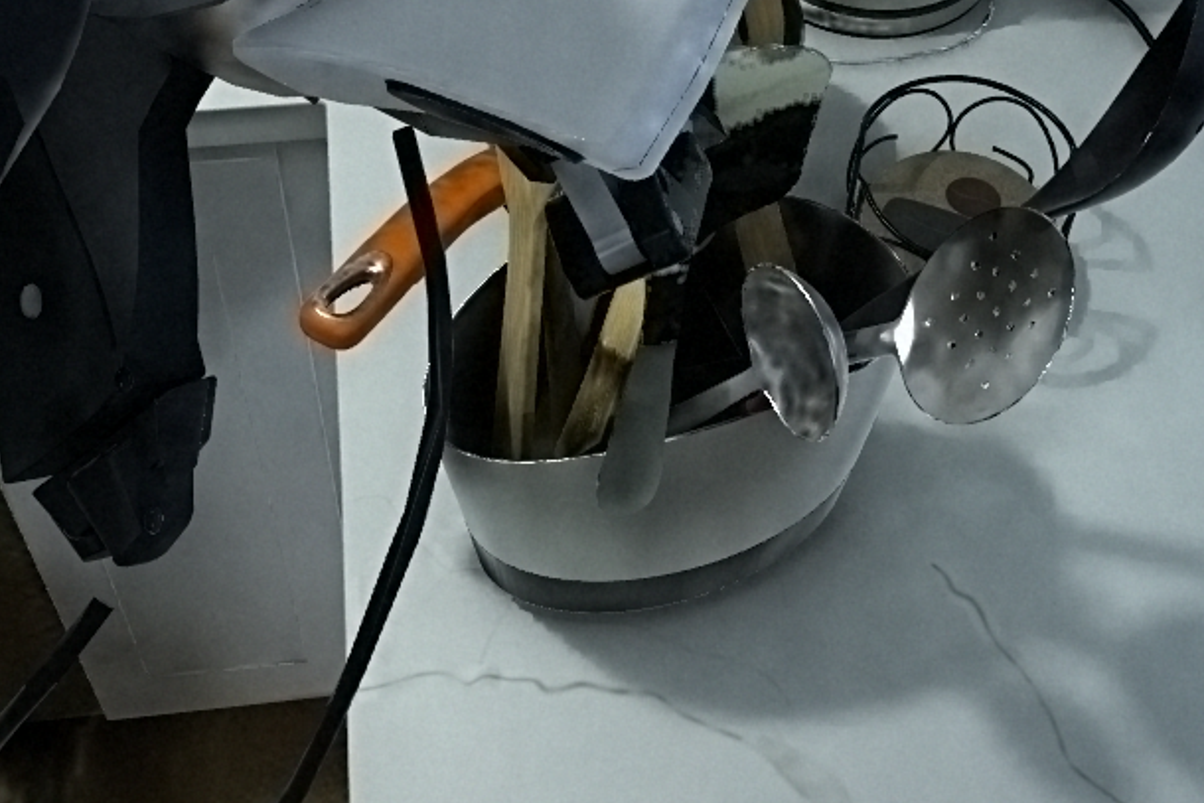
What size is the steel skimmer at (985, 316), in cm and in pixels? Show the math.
Actual size ≈ 8.5 cm
Edge pixels: (906, 390), (1067, 240)
Apparent size = sqrt((1067 - 906)^2 + (390 - 240)^2) = 220 px
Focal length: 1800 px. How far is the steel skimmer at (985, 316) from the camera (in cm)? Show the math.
Distance from the camera = focal length * actual size / apparent size = 1800 * 8.5 / 220 = 69.5 cm
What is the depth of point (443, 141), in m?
0.980
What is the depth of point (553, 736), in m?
0.771
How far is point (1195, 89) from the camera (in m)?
0.607
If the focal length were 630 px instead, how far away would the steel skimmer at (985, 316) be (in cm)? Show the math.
Distance from the camera = focal length * actual size / apparent size = 630 * 8.5 / 220 = 24.3 cm
